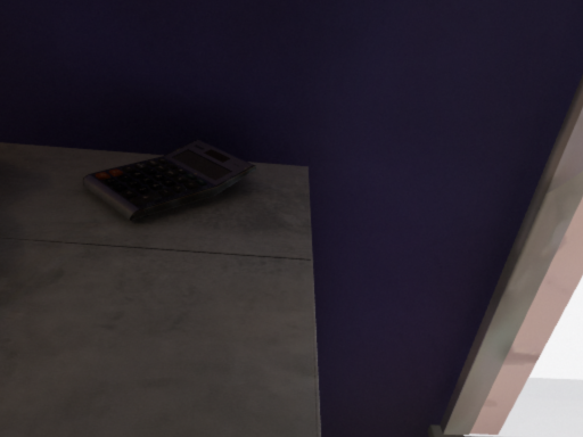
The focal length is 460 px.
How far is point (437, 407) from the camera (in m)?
0.885
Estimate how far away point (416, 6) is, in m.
0.502
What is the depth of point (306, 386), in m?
0.265
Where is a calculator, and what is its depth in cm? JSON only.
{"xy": [187, 164], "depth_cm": 49.1}
